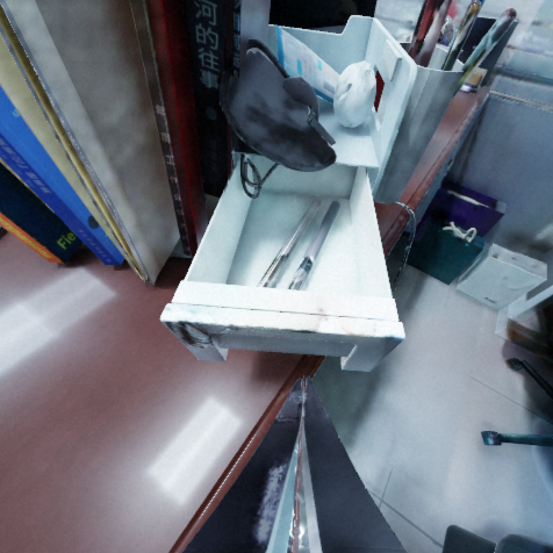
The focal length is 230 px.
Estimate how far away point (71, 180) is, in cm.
16.0
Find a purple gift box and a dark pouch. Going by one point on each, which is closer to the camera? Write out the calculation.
Purple gift box: at (465, 214), depth ~ 114.2 cm
Dark pouch: at (267, 97), depth ~ 16.3 cm
Depths: 16.3 < 114.2
Closer: dark pouch
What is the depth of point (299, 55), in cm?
22.1
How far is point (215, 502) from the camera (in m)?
0.162
